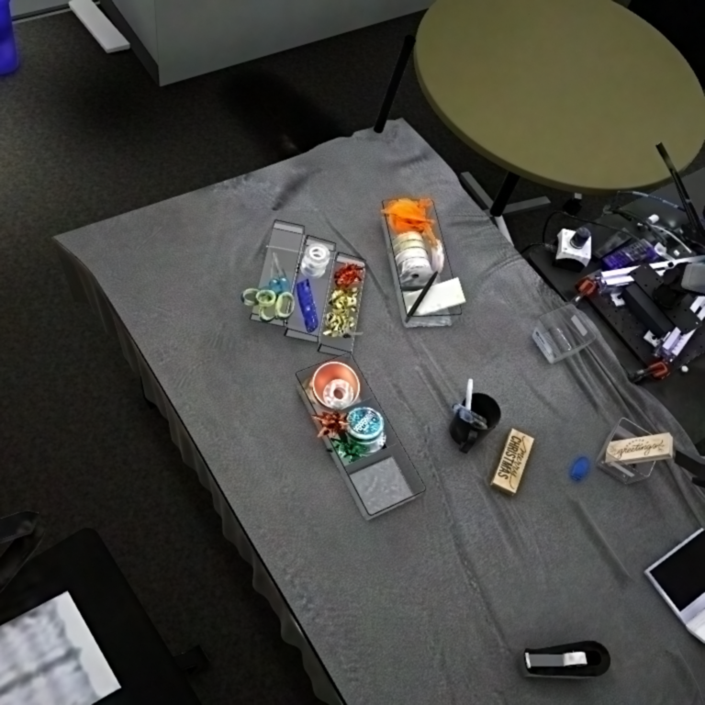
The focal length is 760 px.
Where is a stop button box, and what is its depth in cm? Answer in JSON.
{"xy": [566, 253], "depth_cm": 183.9}
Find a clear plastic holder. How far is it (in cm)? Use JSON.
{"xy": [582, 332], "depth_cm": 172.8}
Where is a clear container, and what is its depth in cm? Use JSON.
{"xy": [638, 473], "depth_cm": 154.2}
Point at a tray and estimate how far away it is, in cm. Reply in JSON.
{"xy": [373, 493], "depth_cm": 150.6}
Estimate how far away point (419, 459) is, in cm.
156.5
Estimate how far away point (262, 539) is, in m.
1.430
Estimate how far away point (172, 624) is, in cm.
201.0
